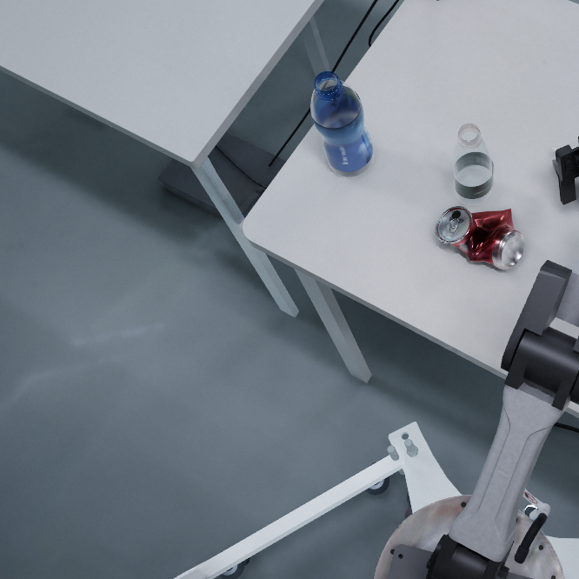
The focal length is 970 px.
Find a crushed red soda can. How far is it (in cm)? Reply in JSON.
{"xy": [490, 234], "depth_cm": 137.7}
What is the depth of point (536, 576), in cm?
119.9
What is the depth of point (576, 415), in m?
1.298
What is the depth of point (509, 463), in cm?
103.3
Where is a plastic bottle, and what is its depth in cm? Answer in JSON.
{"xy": [341, 138], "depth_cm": 136.5}
